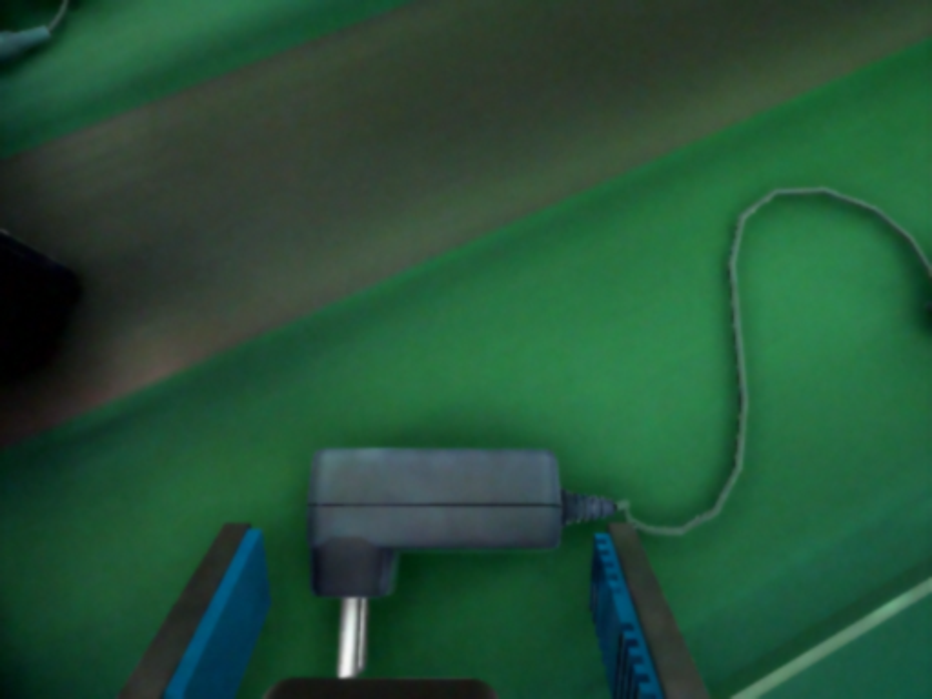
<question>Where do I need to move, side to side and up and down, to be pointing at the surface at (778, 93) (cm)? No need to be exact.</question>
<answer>right: 12, up: 10</answer>
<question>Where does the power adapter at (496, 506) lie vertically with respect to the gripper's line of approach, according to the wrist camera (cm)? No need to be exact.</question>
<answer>up: 1</answer>
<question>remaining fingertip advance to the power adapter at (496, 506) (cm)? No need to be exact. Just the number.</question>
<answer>1</answer>
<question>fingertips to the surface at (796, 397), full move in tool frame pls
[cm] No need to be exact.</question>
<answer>right: 11, up: 2, forward: 6</answer>
